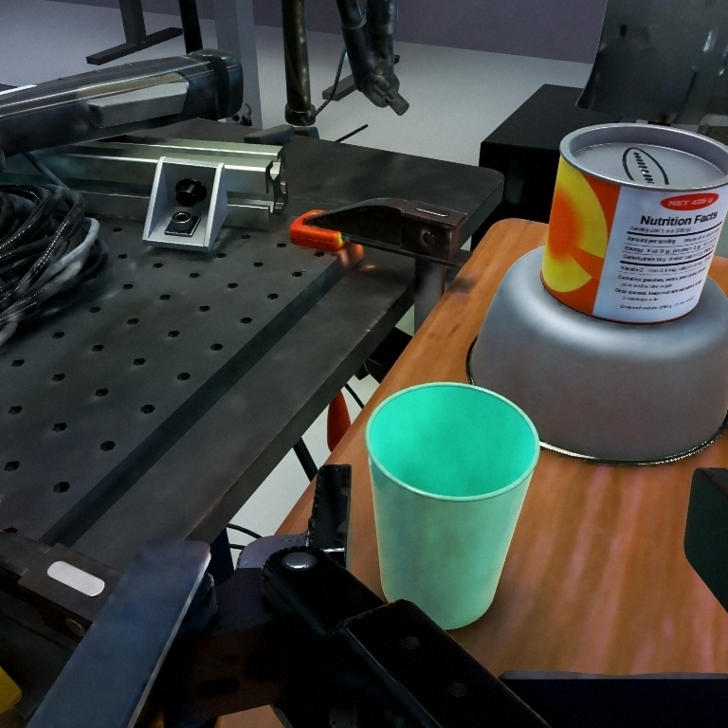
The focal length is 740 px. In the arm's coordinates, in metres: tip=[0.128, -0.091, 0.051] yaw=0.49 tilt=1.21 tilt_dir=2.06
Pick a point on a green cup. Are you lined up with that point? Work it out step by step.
Green cup: pixel (437, 525)
Going straight down, the gripper lands at: (476, 687)
Offset right in the picture: about -0.015 m
Offset up in the picture: about 0.015 m
Picture right, in the arm's axes = (cos(yaw), sin(yaw)) = (cos(0.49), sin(0.49)) = (0.882, 0.471)
Picture up, in the arm's axes = (-sin(yaw), cos(yaw)) = (-0.471, 0.882)
Move = offset right * picture right + offset up * picture up = -0.015 * (0.882, 0.471) + 0.015 * (-0.471, 0.882) = (-0.020, 0.006) m
Goal = tip + move = (0.128, -0.091) + (-0.020, 0.006) = (0.108, -0.085) m
Distance to move = sqrt((-0.020)^2 + 0.006^2) = 0.021 m
Lined up (within 0.02 m)? 0.021 >= 0.02, so no
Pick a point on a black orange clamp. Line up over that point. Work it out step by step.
Black orange clamp: pixel (369, 219)
Going straight down, the gripper lands at: (476, 687)
Offset right in the picture: about -0.035 m
Offset up in the picture: about 0.260 m
Picture right, in the arm's axes = (cos(yaw), sin(yaw)) = (cos(0.49), sin(0.49)) = (0.882, 0.471)
Picture up, in the arm's axes = (-sin(yaw), cos(yaw)) = (-0.471, 0.882)
Move = offset right * picture right + offset up * picture up = -0.035 * (0.882, 0.471) + 0.260 * (-0.471, 0.882) = (-0.153, 0.213) m
Goal = tip + move = (0.128, -0.091) + (-0.153, 0.213) = (-0.025, 0.122) m
Distance to move = sqrt((-0.153)^2 + 0.213^2) = 0.262 m
Lined up before the move (within 0.02 m)? 0.262 >= 0.02, so no
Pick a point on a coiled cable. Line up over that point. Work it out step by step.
Coiled cable: pixel (104, 253)
Going straight down, the gripper lands at: (476, 687)
Offset right in the picture: about -0.179 m
Offset up in the picture: about 0.240 m
Picture right, in the arm's axes = (cos(yaw), sin(yaw)) = (cos(0.49), sin(0.49)) = (0.882, 0.471)
Picture up, in the arm's axes = (-sin(yaw), cos(yaw)) = (-0.471, 0.882)
Move = offset right * picture right + offset up * picture up = -0.179 * (0.882, 0.471) + 0.240 * (-0.471, 0.882) = (-0.271, 0.127) m
Goal = tip + move = (0.128, -0.091) + (-0.271, 0.127) = (-0.143, 0.036) m
Distance to move = sqrt((-0.271)^2 + 0.127^2) = 0.299 m
Lined up before the move (within 0.02 m)? 0.299 >= 0.02, so no
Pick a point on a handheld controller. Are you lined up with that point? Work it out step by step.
Handheld controller: pixel (100, 112)
Going straight down, the gripper lands at: (476, 687)
Offset right in the picture: about -0.190 m
Offset up in the picture: about 0.309 m
Picture right, in the arm's axes = (cos(yaw), sin(yaw)) = (cos(0.49), sin(0.49)) = (0.882, 0.471)
Picture up, in the arm's axes = (-sin(yaw), cos(yaw)) = (-0.471, 0.882)
Move = offset right * picture right + offset up * picture up = -0.190 * (0.882, 0.471) + 0.309 * (-0.471, 0.882) = (-0.313, 0.183) m
Goal = tip + move = (0.128, -0.091) + (-0.313, 0.183) = (-0.185, 0.092) m
Distance to move = sqrt((-0.313)^2 + 0.183^2) = 0.363 m
Lined up (within 0.02 m)? 0.363 >= 0.02, so no
